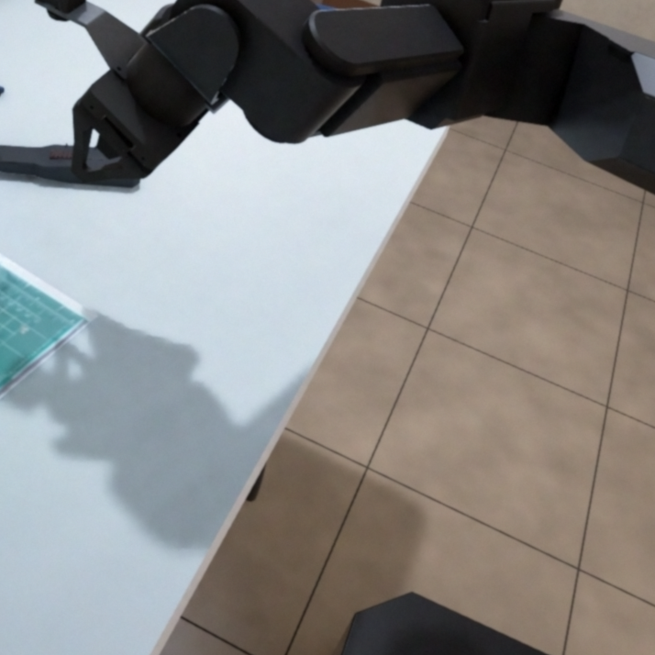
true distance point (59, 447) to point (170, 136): 23.6 cm.
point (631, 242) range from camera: 214.4 cm.
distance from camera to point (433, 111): 59.2 cm.
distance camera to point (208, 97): 47.8 cm.
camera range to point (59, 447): 57.2 cm.
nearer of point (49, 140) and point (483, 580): Point (49, 140).
